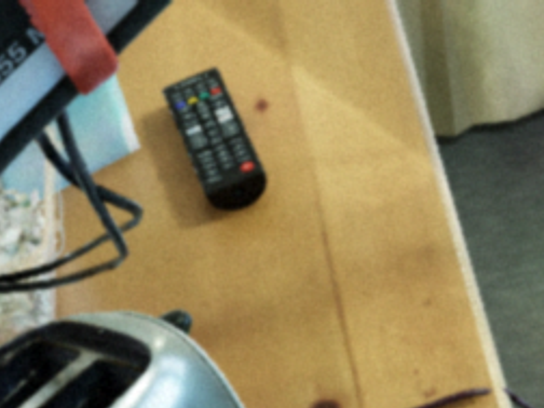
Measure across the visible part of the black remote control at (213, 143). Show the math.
Actual size ≈ 4.4 cm
Edges: (188, 154), (245, 130)
Size in the image = √((245 − 188)² + (154 − 130)²) = 62 px
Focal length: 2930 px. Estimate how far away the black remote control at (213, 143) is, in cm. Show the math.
Distance = focal length × actual size ÷ size in the image = 2930 × 4.4 ÷ 62 = 207.9 cm
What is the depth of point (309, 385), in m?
1.84
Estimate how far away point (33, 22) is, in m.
1.13
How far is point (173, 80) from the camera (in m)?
2.20
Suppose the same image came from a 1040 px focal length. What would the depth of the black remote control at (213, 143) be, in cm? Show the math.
Distance = focal length × actual size ÷ size in the image = 1040 × 4.4 ÷ 62 = 73.8 cm
